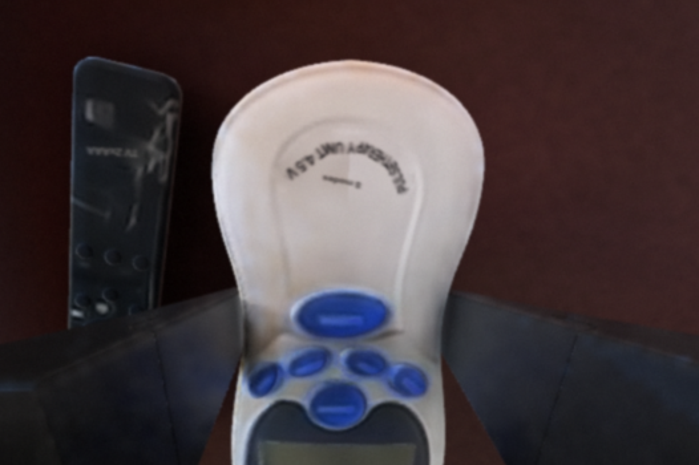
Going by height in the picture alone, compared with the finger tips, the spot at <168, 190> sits higher.
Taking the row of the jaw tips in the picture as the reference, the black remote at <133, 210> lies above it.
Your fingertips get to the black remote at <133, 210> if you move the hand 7.4 cm left, 2.0 cm up and 2.8 cm forward.
